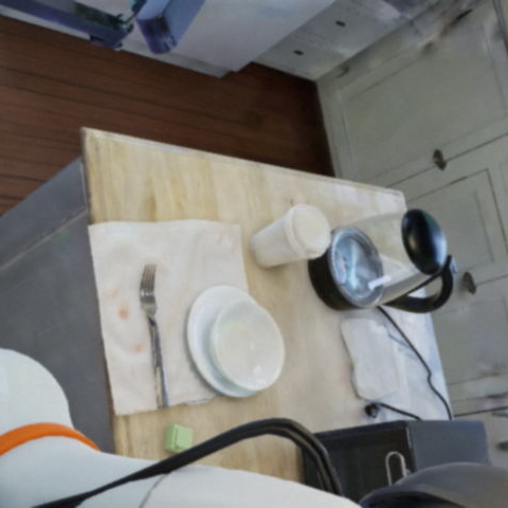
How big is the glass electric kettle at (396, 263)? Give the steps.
Physical span ~ 23.2 cm
Endpoints: (315, 277), (451, 255)
Span in the image = sqrt((451 - 315)**2 + (277 - 255)**2) = 138 px
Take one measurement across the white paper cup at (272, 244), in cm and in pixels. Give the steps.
Physical span ~ 6.3 cm
Endpoints: (265, 228), (281, 263)
Span in the image = sqrt((281 - 265)**2 + (263 - 228)**2) = 38 px
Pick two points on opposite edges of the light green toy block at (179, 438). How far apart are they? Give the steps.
Physical span ~ 3.8 cm
Endpoints: (165, 437), (192, 440)
Span in the image = sqrt((192 - 165)**2 + (440 - 437)**2) = 27 px
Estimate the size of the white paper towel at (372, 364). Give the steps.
Physical span ~ 14.3 cm
Endpoints: (361, 318), (380, 396)
Span in the image = sqrt((380 - 361)**2 + (396 - 318)**2) = 80 px
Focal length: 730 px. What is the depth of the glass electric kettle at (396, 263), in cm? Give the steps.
Depth = focal length * physical span / span in the image = 730 * 23.2 / 138 = 122.7 cm
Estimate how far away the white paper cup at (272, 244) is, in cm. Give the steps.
Depth = focal length * physical span / span in the image = 730 * 6.3 / 38 = 121.0 cm
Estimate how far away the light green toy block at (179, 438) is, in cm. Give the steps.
Depth = focal length * physical span / span in the image = 730 * 3.8 / 27 = 102.7 cm
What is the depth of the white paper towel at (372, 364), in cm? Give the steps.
Depth = focal length * physical span / span in the image = 730 * 14.3 / 80 = 130.5 cm
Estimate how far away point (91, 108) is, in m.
2.270
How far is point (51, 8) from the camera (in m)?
0.678
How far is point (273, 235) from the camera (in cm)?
117.5
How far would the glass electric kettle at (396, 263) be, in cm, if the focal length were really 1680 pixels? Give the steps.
Depth = focal length * physical span / span in the image = 1680 * 23.2 / 138 = 282.4 cm
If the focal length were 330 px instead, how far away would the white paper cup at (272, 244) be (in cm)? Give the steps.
Depth = focal length * physical span / span in the image = 330 * 6.3 / 38 = 54.7 cm
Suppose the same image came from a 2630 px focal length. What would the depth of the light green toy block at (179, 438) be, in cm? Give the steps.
Depth = focal length * physical span / span in the image = 2630 * 3.8 / 27 = 370.1 cm
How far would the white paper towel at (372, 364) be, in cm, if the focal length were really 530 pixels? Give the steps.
Depth = focal length * physical span / span in the image = 530 * 14.3 / 80 = 94.7 cm
